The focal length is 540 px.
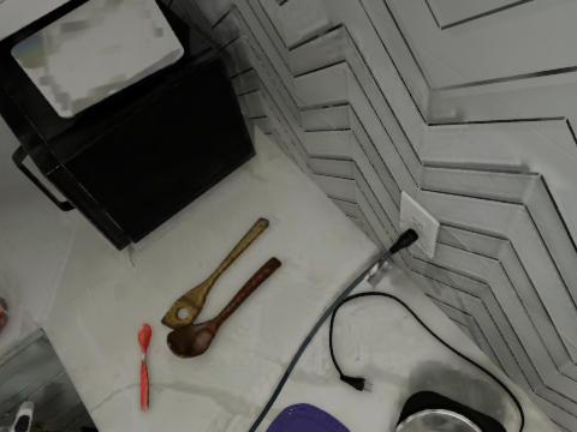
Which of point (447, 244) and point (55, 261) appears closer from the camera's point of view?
point (447, 244)

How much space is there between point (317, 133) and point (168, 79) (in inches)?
11.05

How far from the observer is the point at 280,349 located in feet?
3.401

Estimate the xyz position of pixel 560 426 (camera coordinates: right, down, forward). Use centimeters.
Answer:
(45.4, 35.2, 88.9)

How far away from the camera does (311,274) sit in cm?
110.2

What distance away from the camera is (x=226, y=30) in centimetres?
104.8

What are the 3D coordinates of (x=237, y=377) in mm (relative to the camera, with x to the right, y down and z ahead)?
(-96, 304, 1024)

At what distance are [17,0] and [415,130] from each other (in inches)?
30.06

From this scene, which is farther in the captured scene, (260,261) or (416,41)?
(260,261)

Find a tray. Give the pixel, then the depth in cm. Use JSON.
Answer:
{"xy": [123, 54], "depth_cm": 97.0}

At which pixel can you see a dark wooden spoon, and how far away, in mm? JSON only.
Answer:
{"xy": [186, 348], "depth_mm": 1043}

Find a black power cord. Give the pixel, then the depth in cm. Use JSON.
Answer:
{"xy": [355, 382], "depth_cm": 96.9}

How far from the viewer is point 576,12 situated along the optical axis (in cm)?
37.8

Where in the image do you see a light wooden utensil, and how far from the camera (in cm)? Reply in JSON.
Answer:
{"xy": [186, 301], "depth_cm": 110.6}

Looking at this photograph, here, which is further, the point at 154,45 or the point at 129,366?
the point at 129,366

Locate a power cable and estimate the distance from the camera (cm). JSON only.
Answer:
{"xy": [374, 276], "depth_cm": 86.5}

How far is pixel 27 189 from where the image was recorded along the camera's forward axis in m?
1.318

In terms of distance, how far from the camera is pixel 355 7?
0.616 metres

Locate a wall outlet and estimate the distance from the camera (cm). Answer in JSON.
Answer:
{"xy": [412, 213], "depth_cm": 82.8}

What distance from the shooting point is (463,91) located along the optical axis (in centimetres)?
54.5

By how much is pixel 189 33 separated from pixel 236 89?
0.830ft

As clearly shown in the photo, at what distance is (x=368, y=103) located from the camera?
0.739 metres

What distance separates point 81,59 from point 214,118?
0.258 metres
